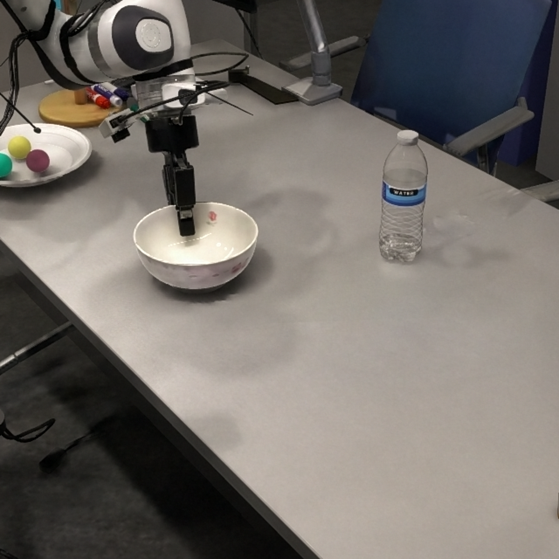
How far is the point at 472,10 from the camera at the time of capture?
232.5 centimetres

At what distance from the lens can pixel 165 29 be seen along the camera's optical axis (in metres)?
1.454

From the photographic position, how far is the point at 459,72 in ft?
7.720

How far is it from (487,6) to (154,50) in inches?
43.40

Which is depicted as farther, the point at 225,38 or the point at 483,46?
the point at 225,38

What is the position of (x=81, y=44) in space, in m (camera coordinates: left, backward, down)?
(0.271, -1.431, -0.322)

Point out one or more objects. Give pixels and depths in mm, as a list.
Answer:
- mauve ball (35, 161): 1760 mm
- clear water bottle (408, 241): 1527 mm
- white bowl (224, 239): 1554 mm
- yellow ball (16, 150): 1805 mm

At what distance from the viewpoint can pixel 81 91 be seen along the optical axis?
6.524 ft

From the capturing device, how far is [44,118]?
6.464 ft

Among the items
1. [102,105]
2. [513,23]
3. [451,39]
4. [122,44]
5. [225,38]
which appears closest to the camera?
[122,44]

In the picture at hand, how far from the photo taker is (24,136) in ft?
6.163

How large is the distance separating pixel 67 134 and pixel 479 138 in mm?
817

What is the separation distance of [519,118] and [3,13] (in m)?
1.307

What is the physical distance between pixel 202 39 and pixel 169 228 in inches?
62.13

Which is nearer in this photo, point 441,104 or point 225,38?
point 441,104

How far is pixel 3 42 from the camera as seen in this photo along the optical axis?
8.666 feet

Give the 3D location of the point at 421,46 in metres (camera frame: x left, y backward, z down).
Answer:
(-0.331, -2.438, -0.542)

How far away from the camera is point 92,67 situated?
4.733 feet
